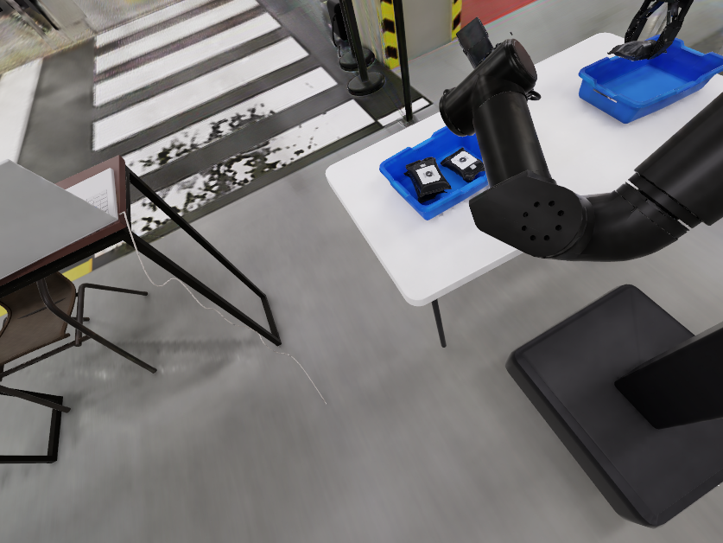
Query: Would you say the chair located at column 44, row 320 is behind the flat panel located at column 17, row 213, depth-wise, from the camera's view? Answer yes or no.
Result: Yes.
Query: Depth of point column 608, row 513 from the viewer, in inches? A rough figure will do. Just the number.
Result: 38
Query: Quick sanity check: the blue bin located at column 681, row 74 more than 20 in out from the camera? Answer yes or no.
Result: Yes.
